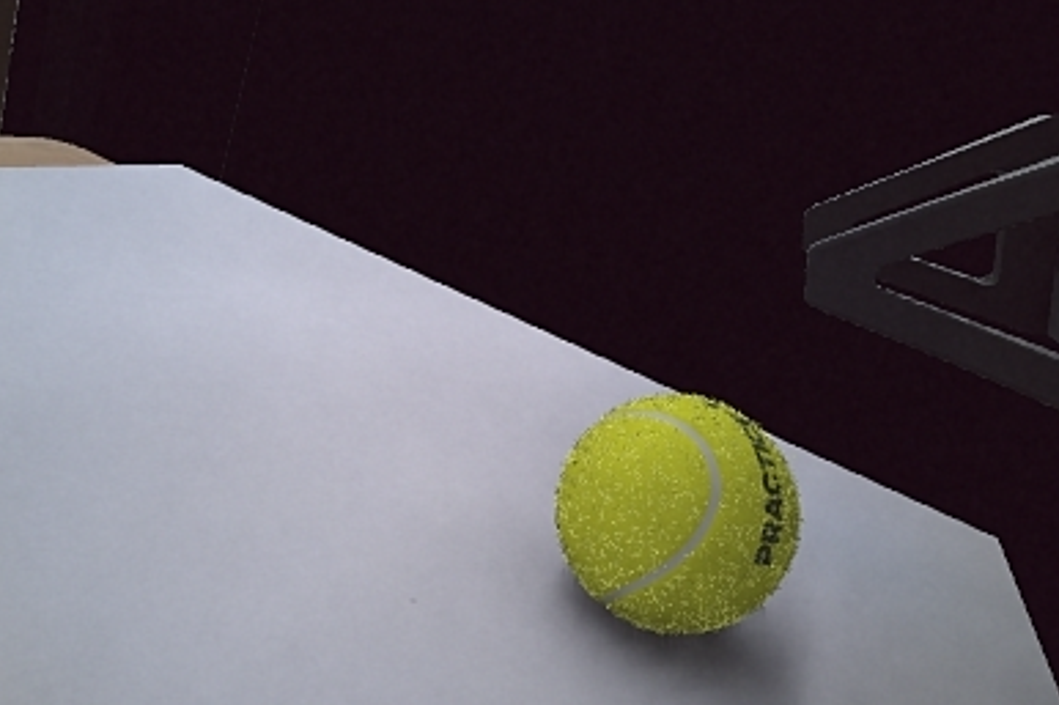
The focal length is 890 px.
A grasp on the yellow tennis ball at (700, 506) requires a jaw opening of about 6.2 cm.
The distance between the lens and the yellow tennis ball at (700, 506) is 22.1 cm.
